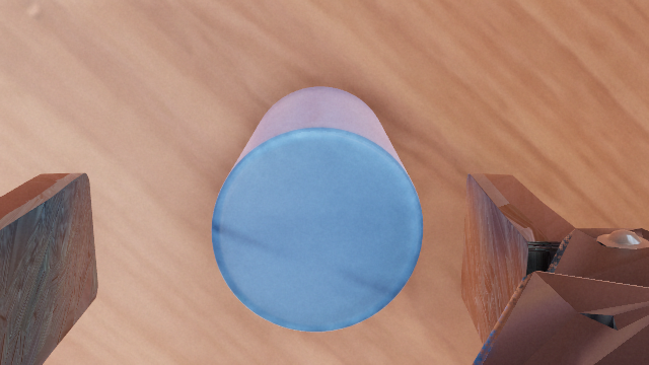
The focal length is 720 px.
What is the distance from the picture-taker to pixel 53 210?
99mm

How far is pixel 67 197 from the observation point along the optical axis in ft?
0.34

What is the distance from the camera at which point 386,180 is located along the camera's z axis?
98 mm

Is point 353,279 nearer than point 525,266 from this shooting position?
No

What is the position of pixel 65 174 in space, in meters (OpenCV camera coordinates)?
(-0.040, -0.001, 0.111)

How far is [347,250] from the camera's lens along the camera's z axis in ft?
0.33

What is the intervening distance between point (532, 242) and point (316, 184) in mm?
31

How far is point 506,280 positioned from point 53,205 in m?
0.06

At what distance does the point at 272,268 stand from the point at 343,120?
24 mm

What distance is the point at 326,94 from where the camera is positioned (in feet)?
0.45

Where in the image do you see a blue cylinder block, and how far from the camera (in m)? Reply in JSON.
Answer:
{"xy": [335, 244], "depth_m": 0.100}

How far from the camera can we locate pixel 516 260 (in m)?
0.08

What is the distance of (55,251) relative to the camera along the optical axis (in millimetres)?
99

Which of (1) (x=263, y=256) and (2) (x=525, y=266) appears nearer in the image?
(2) (x=525, y=266)

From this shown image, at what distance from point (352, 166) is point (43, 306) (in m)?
0.04

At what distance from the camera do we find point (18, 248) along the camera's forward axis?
0.289ft

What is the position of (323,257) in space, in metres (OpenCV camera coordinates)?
(0.000, 0.010, 0.100)

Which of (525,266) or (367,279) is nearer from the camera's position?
(525,266)
